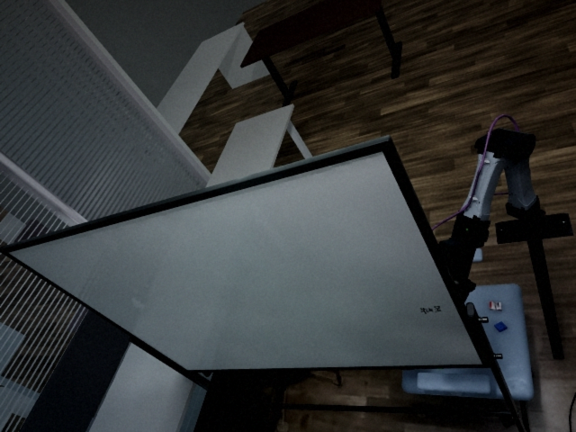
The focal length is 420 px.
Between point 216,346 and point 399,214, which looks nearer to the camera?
point 399,214

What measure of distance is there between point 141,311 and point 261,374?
86.3 cm

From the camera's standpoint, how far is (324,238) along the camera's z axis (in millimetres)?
935

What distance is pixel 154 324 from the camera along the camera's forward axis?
4.908 ft

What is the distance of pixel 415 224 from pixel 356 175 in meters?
0.174

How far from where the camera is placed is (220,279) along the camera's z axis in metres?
1.162

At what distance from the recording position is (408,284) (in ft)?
3.322

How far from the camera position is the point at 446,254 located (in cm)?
111.7

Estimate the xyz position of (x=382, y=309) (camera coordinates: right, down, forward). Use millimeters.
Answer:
(252, 247, 1121)

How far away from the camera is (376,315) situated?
1153mm

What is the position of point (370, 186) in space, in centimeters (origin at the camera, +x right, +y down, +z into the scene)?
(15.4, -5.5, 79.0)

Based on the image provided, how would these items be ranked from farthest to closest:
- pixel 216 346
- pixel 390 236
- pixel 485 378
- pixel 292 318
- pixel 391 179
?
pixel 216 346 > pixel 485 378 > pixel 292 318 > pixel 390 236 > pixel 391 179

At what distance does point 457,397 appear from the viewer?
1.934m

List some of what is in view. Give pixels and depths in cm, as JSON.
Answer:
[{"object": "whiteboard", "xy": [279, 264], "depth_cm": 104.9}]

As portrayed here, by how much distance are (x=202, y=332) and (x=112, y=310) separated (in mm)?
319

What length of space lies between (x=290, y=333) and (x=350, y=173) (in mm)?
735

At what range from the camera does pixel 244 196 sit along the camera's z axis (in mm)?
879

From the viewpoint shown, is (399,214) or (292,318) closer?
(399,214)
